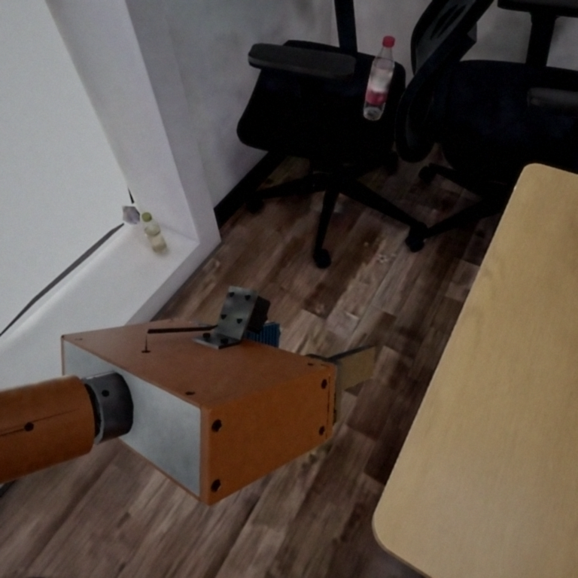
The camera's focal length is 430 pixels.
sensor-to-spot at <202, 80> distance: 48.4 inches
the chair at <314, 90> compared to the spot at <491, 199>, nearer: the chair at <314, 90>
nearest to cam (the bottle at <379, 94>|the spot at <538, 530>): the spot at <538, 530>
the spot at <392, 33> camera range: 64.8 inches
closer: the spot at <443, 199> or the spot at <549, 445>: the spot at <549, 445>
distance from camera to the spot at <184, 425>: 7.3 inches
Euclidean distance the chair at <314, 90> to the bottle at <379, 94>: 9.7 inches
